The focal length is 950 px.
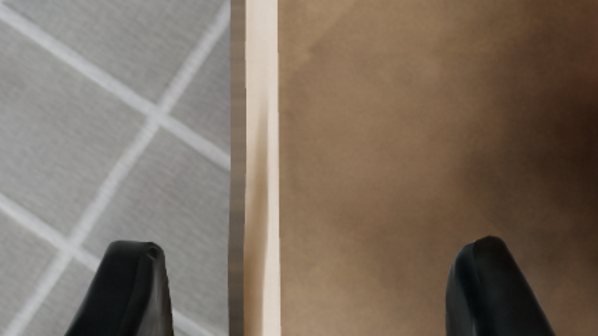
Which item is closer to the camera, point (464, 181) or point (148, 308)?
point (148, 308)

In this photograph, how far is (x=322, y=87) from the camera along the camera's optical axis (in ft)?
0.73

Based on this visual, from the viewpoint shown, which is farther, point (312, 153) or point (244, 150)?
point (312, 153)

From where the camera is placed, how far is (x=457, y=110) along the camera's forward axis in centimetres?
22.4

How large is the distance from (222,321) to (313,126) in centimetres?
5.2

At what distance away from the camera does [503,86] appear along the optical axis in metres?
0.22

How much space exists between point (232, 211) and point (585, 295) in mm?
147

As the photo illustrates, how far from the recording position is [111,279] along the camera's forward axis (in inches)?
4.06

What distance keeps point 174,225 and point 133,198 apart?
0.01 meters

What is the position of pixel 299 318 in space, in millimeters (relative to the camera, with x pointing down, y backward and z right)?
(36, -227, 0)

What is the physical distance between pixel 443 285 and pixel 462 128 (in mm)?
37

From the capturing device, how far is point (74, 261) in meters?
0.23

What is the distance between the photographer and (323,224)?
226 mm

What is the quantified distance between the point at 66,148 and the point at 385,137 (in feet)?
0.25

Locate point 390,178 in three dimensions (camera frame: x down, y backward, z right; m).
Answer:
(0.003, -0.225, 0.022)

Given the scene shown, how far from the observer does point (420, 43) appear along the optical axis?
0.22m

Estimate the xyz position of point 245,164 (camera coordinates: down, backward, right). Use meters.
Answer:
(0.000, -0.103, -0.006)

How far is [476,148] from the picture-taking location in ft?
0.74

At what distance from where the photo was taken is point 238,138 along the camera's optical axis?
103 millimetres

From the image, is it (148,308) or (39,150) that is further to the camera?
(39,150)

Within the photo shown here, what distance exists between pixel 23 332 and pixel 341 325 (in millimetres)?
77
